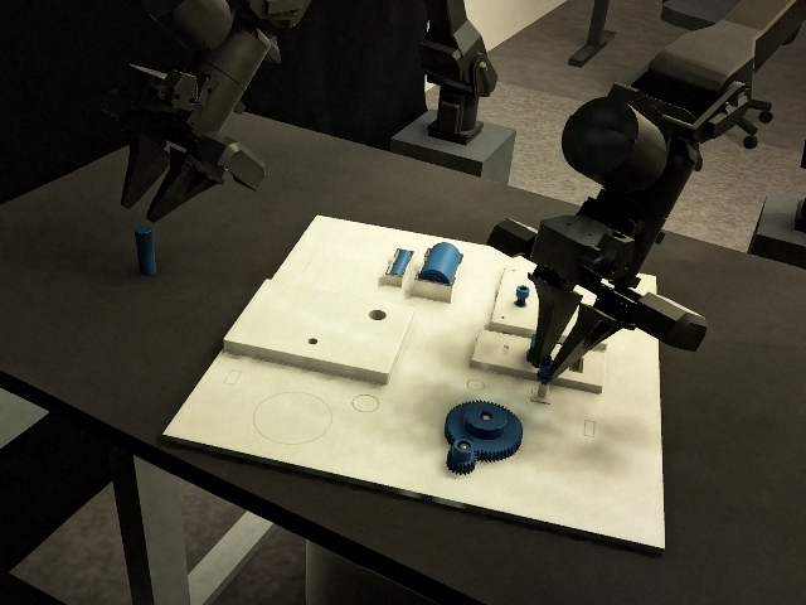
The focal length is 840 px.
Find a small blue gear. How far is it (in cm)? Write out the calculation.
Position in the image: (461, 458)
Edge pixels: (459, 472), (464, 438)
Apparent size = √((464 - 459)² + (472 - 438)²) = 34 px
Physical size ≈ 2.6 cm
Depth = focal length × physical size / apparent size = 840 × 2.6 / 34 = 64.2 cm
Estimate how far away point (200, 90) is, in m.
0.78
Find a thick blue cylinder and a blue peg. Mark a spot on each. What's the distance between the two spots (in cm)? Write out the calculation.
Thick blue cylinder: at (441, 270), depth ≈ 82.6 cm
Blue peg: at (146, 247), depth ≈ 83.0 cm
Gap across the image ≈ 29.1 cm
Depth gap = 83.0 - 82.6 = 0.4 cm
Distance = √(gap across the image² + depth gap²) = √(29.1² + 0.4²) = 29.1 cm
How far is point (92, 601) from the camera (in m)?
1.51
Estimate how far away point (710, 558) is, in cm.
60.0
